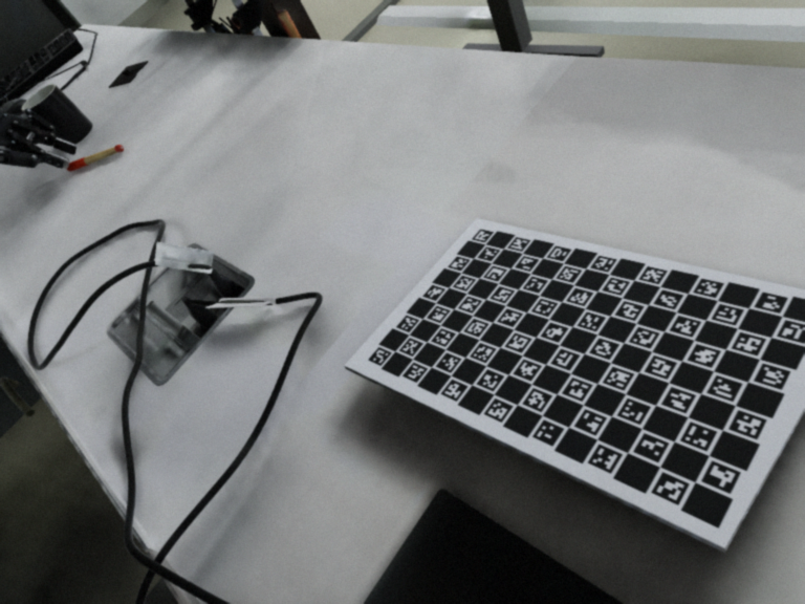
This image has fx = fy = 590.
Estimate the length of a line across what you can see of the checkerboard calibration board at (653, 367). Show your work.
Actual size ≈ 30.5 cm
Endpoints: (437, 262), (791, 434)
Apparent size = √((791 - 437)² + (434 - 262)²) = 394 px
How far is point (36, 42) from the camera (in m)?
1.82
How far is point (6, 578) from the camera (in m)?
1.58
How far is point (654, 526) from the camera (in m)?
0.37
